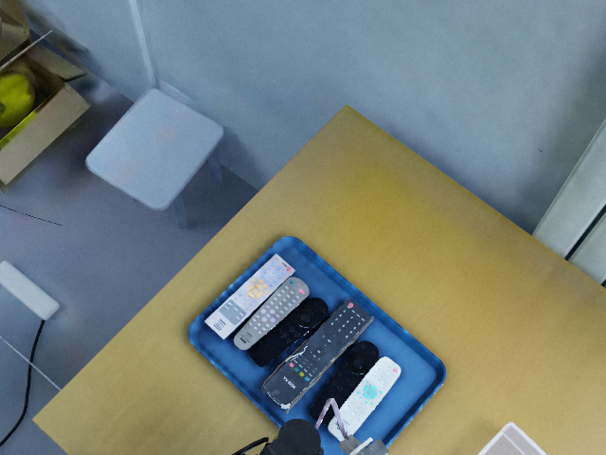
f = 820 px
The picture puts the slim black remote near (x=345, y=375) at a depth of 1.3 meters.
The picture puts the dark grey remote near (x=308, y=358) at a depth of 1.3 meters.
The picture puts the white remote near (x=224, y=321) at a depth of 1.4 meters.
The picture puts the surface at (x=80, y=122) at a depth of 2.4 meters.
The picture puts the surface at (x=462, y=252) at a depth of 1.4 meters.
